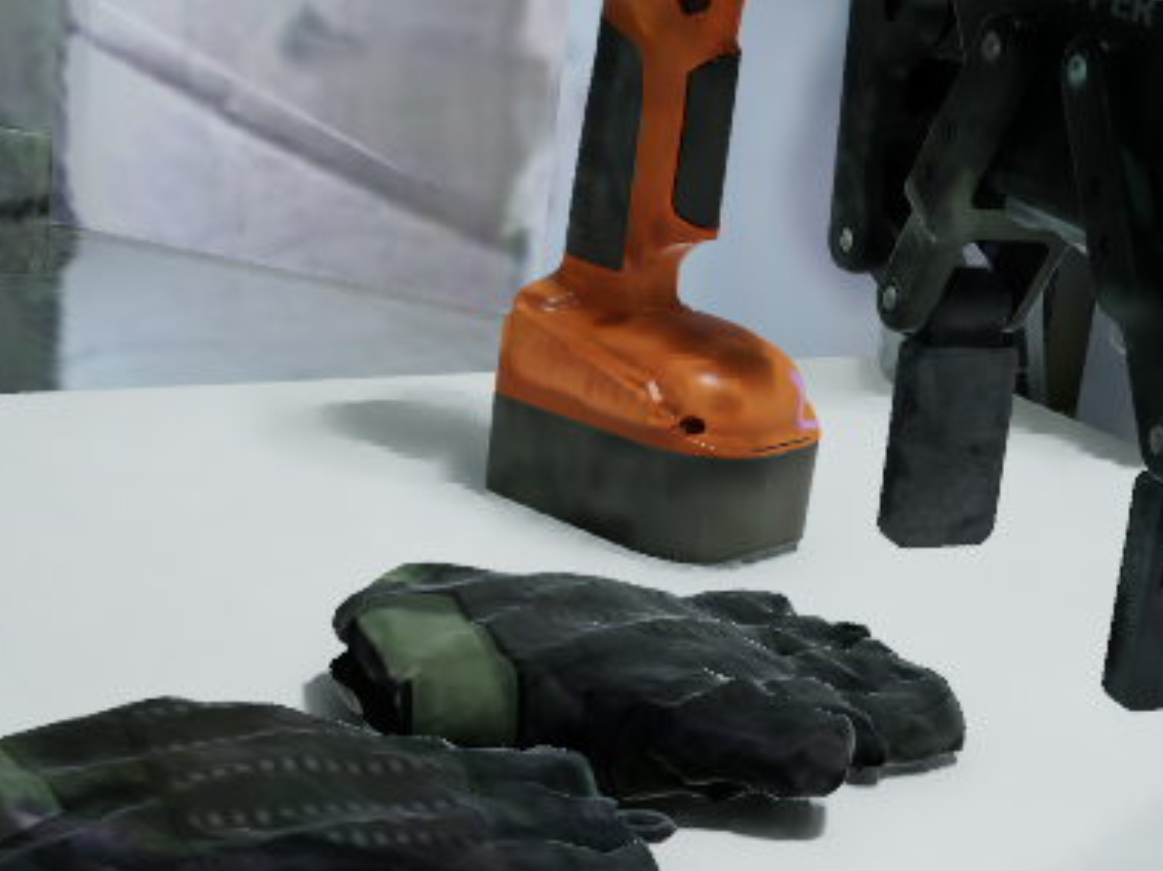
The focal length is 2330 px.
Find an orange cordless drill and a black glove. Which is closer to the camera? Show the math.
Orange cordless drill: at (598, 398), depth ≈ 76.3 cm
Black glove: at (506, 635), depth ≈ 59.4 cm
Comparison: 59.4 < 76.3
Closer to the camera: black glove
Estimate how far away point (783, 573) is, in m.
0.76
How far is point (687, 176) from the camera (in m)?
0.76
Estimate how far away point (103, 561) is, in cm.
69.8
